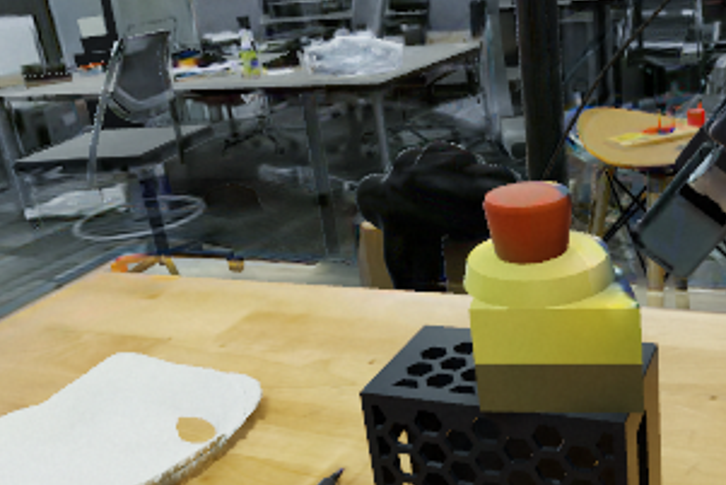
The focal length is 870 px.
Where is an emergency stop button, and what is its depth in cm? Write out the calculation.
Pixel: (551, 300)
Endpoints: (548, 181), (556, 412)
Size in the image = √((556 − 548)² + (412 − 181)²) = 231 px
True size ≈ 10.5 cm
Depth = focal length × true size ÷ size in the image = 870 × 10.5 ÷ 231 = 39.5 cm
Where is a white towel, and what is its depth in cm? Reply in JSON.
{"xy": [10, 471], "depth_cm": 62.2}
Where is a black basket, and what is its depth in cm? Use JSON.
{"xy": [560, 474], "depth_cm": 49.3}
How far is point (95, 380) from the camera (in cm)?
73.7
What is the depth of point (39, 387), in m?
0.78
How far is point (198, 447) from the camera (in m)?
0.63
